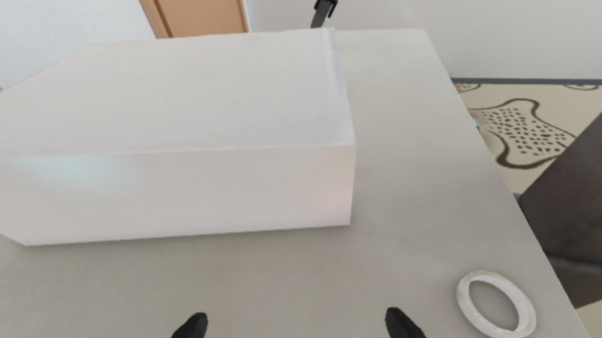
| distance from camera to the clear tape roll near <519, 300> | 0.177 m |
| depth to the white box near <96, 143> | 0.161 m |
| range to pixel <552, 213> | 0.296 m |
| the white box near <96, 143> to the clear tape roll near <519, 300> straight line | 0.331 m |
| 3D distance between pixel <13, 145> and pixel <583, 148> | 0.540 m |
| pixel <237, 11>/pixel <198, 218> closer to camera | pixel <198, 218> |
